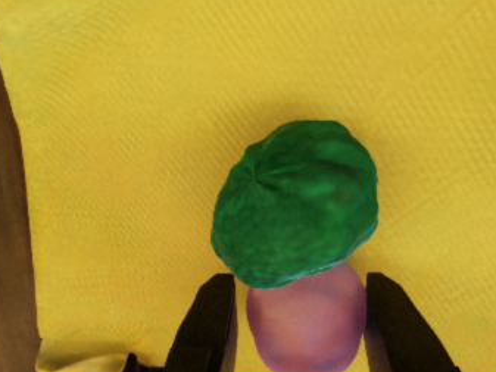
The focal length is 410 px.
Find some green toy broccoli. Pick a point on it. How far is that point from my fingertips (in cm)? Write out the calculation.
Where the fingertips would meet: pixel (300, 299), depth ≈ 15.1 cm
Green toy broccoli: pixel (281, 186), depth ≈ 10.8 cm
Ahead = object depth - fingertip depth = 10.8 - 15.1 = -4.3 cm
Right of the fingertips ≈ -0.7 cm
Down from the fingertips ≈ -4.8 cm
Total distance = √(ahead² + right² + down²) = √((-4.3)² + (-0.7)² + (-4.8)²) = 6.5 cm
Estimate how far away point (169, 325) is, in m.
0.168
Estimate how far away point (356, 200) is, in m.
0.105
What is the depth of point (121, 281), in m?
0.161
